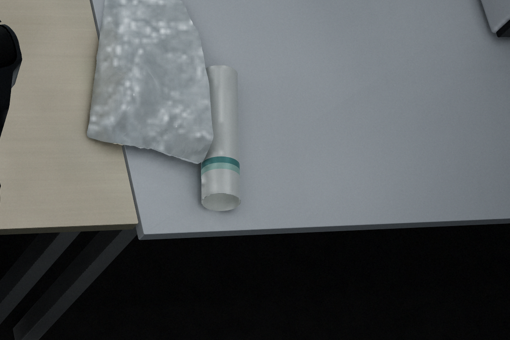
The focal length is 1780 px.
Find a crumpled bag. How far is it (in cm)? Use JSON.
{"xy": [134, 75], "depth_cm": 305.3}
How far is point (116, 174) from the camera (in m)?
3.053
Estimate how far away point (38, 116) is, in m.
3.041
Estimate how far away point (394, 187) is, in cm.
329.2
